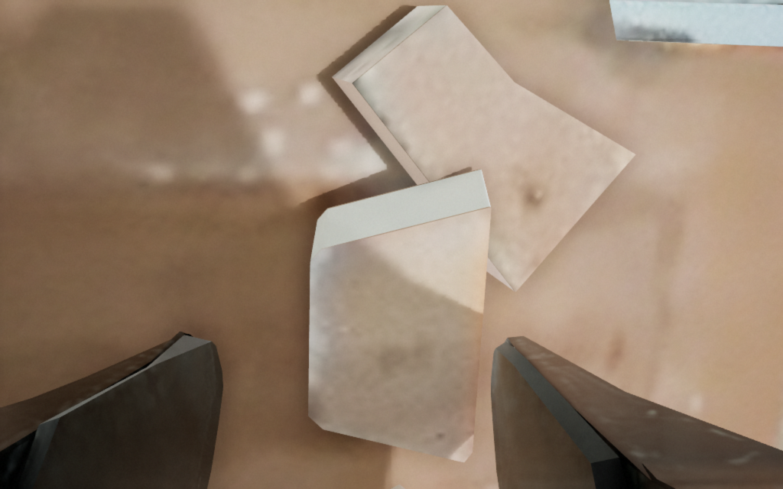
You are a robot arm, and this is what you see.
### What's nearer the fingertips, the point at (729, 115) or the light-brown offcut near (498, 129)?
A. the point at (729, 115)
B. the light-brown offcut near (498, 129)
B. the light-brown offcut near (498, 129)

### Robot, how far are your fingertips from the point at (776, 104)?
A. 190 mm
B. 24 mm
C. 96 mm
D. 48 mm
C. 96 mm

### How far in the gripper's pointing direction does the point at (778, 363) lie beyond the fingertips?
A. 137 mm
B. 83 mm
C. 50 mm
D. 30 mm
D. 30 mm

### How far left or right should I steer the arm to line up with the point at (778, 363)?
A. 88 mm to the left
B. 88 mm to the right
B. 88 mm to the right

